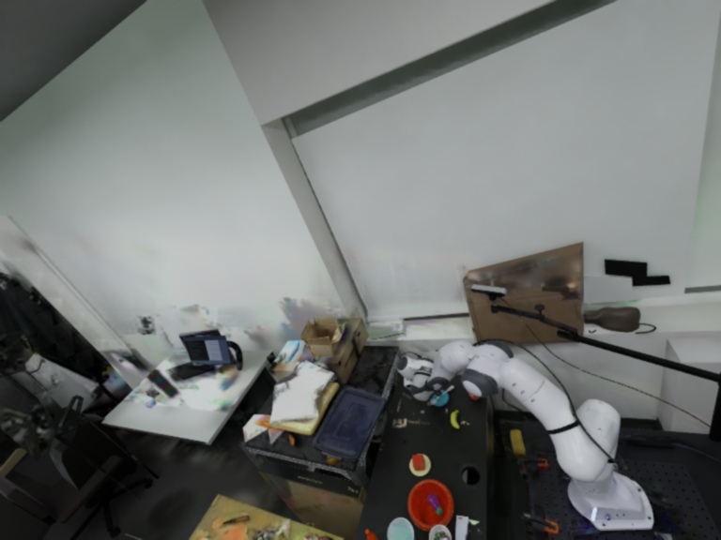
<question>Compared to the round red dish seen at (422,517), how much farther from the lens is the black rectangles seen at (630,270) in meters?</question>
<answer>around 0.36 meters</answer>
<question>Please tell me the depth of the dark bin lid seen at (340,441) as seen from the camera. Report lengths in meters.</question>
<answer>around 1.53 meters</answer>
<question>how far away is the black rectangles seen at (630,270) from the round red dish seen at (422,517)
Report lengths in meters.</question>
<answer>around 1.52 meters</answer>
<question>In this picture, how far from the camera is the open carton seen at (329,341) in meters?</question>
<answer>around 1.85 meters</answer>
